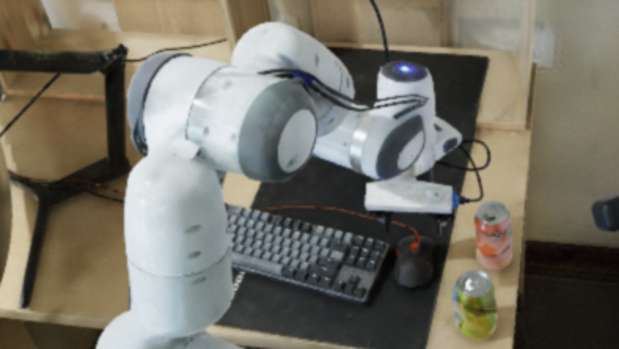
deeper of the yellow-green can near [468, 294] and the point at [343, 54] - the point at [343, 54]
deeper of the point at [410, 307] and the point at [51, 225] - the point at [51, 225]
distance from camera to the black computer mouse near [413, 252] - 1.61 meters
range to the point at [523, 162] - 1.79 meters
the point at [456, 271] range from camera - 1.62 meters
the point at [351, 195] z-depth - 1.78 meters
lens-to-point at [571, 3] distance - 1.94 meters
